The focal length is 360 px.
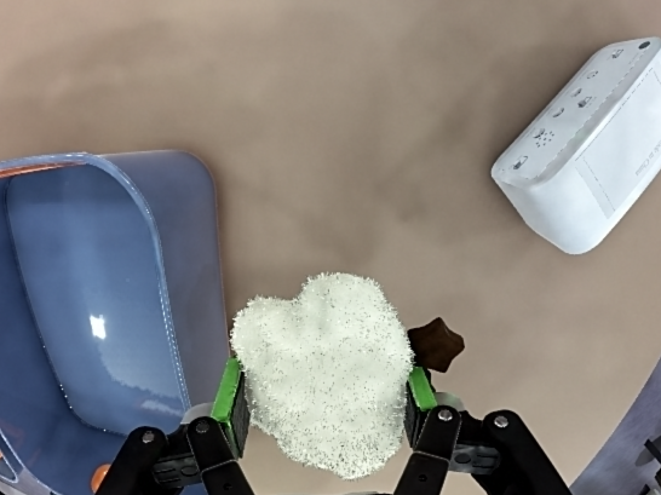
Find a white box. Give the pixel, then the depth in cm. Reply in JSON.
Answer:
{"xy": [567, 168], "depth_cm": 13.6}

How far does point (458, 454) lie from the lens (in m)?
0.101

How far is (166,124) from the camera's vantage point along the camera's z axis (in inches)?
7.73

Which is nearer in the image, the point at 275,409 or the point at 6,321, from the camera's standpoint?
the point at 275,409

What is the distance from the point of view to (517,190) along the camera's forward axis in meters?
0.163

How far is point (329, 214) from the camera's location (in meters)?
0.216

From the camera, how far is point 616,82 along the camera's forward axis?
0.132 m

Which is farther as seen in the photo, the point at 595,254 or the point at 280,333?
the point at 595,254

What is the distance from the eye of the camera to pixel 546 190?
143mm

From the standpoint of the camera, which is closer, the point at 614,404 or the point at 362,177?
the point at 362,177

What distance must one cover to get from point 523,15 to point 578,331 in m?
0.235

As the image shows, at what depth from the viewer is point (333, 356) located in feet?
0.370

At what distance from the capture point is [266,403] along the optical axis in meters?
0.125

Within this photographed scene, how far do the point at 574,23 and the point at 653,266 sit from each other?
20.2cm

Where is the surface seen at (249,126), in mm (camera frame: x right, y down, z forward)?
(-45, -71, 198)

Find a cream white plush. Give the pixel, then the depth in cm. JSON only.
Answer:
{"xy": [354, 384], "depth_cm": 11.4}

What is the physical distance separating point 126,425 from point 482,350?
1.056 feet

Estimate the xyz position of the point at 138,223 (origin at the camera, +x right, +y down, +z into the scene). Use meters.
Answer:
(-0.120, -0.018, 0.206)

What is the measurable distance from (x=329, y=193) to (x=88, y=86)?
176 millimetres
